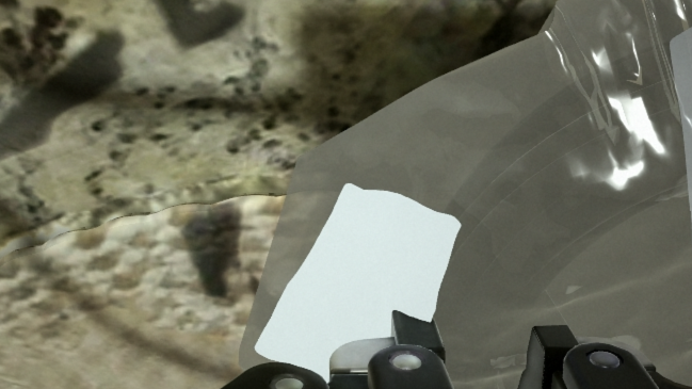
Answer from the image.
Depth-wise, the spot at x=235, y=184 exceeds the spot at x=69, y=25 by 31 mm.
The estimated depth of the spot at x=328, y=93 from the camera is 174 mm.
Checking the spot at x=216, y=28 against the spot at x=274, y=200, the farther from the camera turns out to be the spot at x=274, y=200.
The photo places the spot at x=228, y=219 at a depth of 193 mm.
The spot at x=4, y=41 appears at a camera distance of 164 mm.
